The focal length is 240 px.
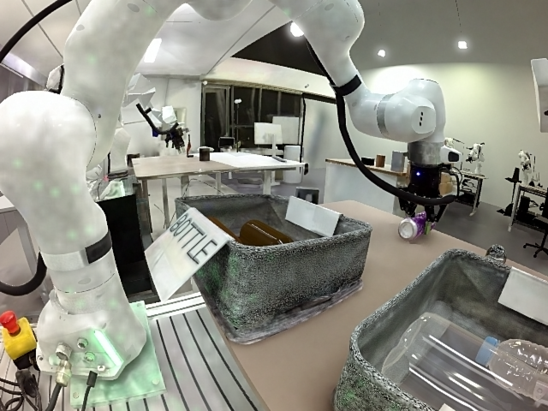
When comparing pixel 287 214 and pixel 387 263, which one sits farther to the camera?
pixel 287 214

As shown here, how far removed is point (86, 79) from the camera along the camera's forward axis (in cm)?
20.1

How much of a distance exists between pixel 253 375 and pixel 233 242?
132 mm

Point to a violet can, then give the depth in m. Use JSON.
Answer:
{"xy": [408, 226], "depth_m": 0.496}

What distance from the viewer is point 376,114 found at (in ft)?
1.354

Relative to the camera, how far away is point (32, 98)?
0.122 m

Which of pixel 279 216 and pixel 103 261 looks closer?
pixel 103 261

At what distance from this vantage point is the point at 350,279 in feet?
1.083

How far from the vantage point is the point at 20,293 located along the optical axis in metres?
0.225

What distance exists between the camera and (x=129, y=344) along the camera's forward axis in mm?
291

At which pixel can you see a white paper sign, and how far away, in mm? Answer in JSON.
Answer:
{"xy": [179, 242], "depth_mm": 265}

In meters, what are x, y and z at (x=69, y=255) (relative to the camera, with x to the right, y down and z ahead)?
(-0.245, 0.060, 0.216)

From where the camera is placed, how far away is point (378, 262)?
1.354 feet

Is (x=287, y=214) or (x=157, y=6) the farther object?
(x=287, y=214)

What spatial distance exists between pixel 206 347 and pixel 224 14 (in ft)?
1.839

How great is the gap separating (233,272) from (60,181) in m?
0.197

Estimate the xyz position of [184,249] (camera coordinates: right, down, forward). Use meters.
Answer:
(-0.097, 0.048, 0.249)

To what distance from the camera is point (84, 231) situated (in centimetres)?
22.7

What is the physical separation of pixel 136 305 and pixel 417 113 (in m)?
0.677
